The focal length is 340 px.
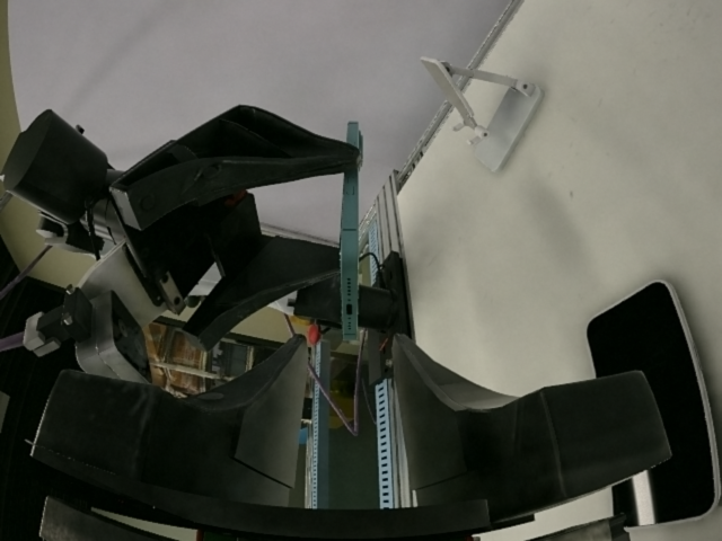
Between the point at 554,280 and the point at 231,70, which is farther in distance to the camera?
the point at 231,70

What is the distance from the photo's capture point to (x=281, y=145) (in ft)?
0.601

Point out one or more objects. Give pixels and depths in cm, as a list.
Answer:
- white phone stand [525,92]: 30.4 cm

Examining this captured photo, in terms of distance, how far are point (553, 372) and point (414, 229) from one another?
1.108ft

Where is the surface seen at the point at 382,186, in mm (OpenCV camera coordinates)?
(48, -182, 727)

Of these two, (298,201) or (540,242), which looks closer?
(540,242)

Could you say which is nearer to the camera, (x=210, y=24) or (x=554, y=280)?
(x=554, y=280)

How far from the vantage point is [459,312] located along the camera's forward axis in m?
0.374

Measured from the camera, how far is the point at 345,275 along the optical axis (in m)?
0.142

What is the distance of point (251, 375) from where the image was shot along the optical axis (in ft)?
0.307

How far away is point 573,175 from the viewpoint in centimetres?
25.3

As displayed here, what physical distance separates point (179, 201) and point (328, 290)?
307 mm

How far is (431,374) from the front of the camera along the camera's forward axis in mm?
94

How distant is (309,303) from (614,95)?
0.409 meters

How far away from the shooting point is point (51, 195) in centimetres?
14.3

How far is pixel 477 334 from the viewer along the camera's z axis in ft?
1.102

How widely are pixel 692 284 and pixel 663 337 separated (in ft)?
0.126

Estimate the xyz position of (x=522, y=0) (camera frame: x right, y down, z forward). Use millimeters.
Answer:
(240, -401, 359)
